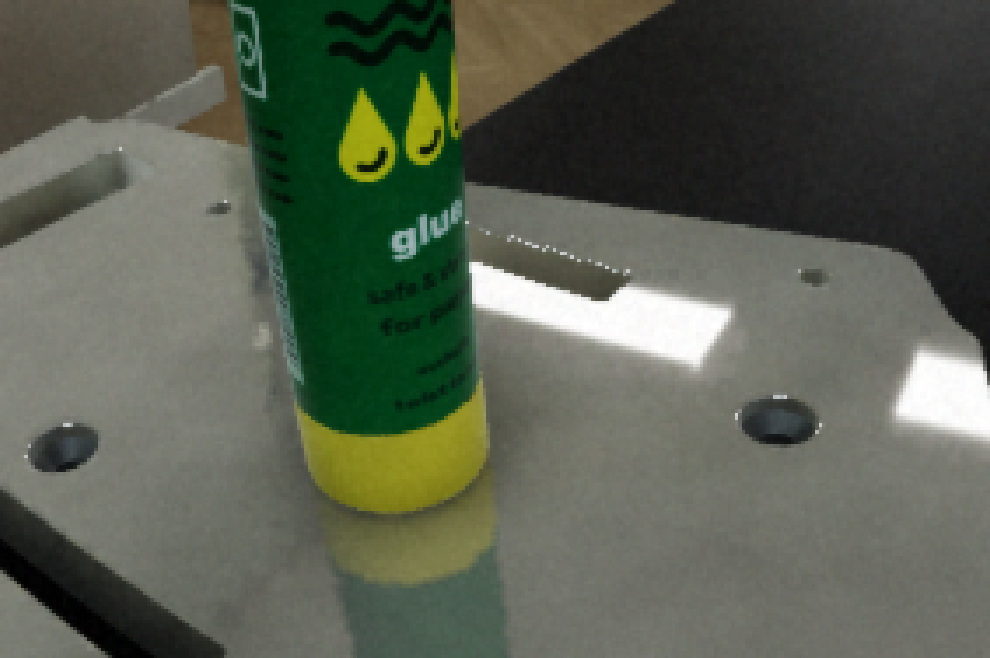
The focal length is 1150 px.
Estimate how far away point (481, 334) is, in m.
0.21
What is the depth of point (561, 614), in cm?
15.1
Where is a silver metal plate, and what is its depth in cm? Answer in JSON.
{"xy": [767, 610], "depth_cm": 15.2}
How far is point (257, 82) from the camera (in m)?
0.14
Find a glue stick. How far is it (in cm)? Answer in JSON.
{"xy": [355, 61], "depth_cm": 13.4}
